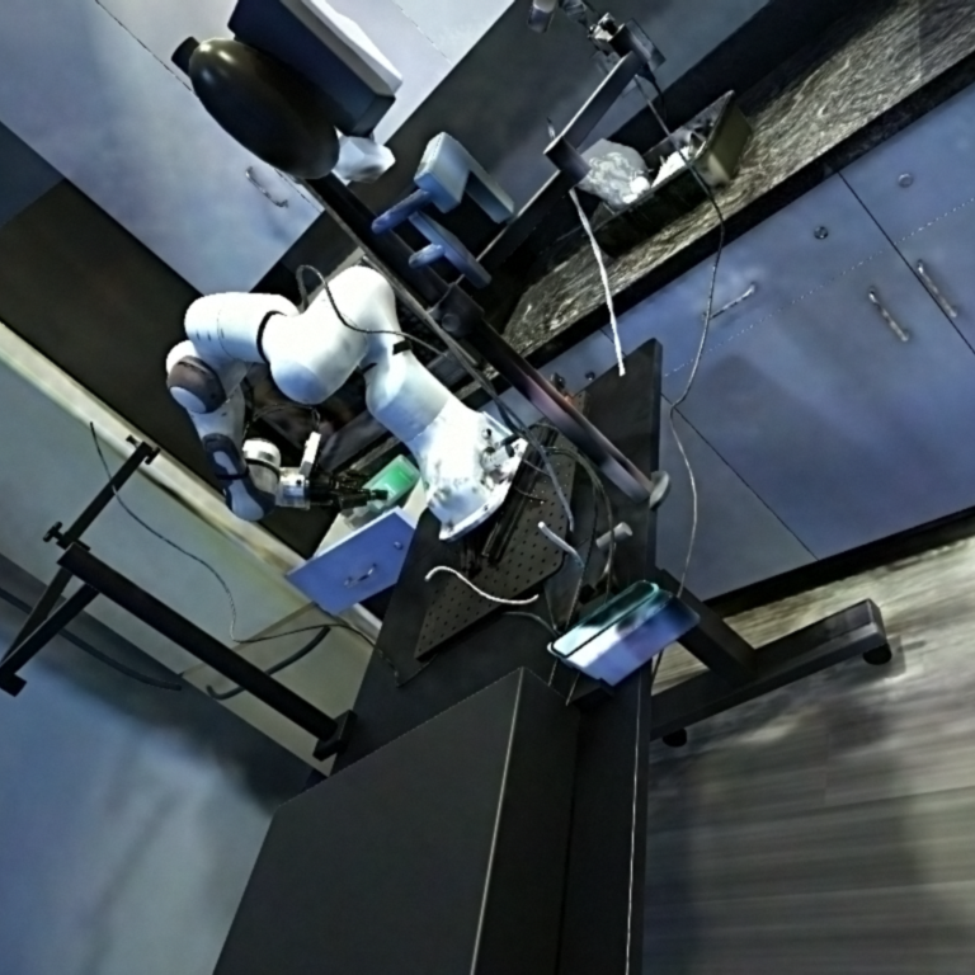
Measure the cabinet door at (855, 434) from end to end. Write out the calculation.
Real span: about 49.8 cm
Endpoints: (765, 503), (969, 348)
Apparent span = sqrt((969 - 765)^2 + (503 - 348)^2) = 256 px
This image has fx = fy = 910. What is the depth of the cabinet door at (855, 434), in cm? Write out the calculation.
Distance = focal length * real span / apparent span = 910 * 49.8 / 256 = 177.0 cm
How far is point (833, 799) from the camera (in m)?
1.617
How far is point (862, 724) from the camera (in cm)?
167.8
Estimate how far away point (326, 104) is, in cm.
94.2
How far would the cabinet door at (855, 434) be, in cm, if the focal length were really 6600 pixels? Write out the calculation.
Distance = focal length * real span / apparent span = 6600 * 49.8 / 256 = 1283.9 cm
